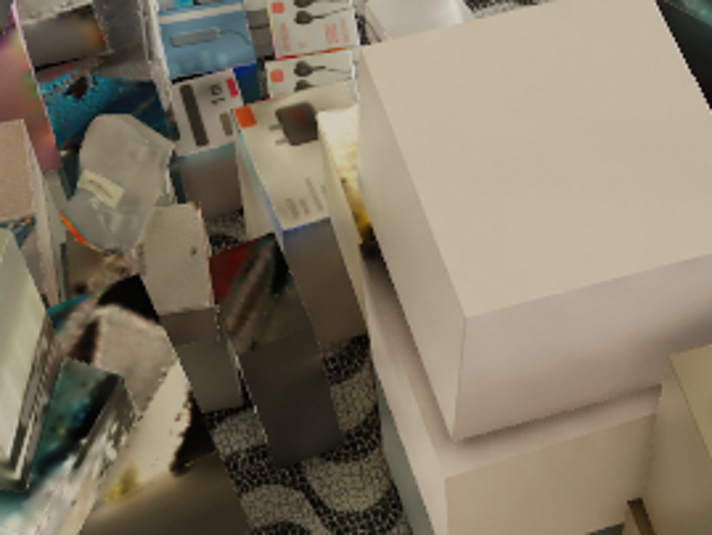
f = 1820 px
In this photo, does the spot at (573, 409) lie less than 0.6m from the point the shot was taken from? No
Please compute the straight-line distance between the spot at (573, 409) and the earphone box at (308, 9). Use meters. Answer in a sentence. The real-world distance between the spot at (573, 409) and the earphone box at (308, 9) is approximately 0.59m.
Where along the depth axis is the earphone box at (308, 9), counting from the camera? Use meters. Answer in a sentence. The depth of the earphone box at (308, 9) is 1.61m.
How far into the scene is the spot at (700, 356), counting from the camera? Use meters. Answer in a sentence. The spot at (700, 356) lies at roughly 1.07m from the camera.
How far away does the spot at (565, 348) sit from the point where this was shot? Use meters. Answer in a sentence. In camera coordinates, the spot at (565, 348) has a depth of 1.06m.
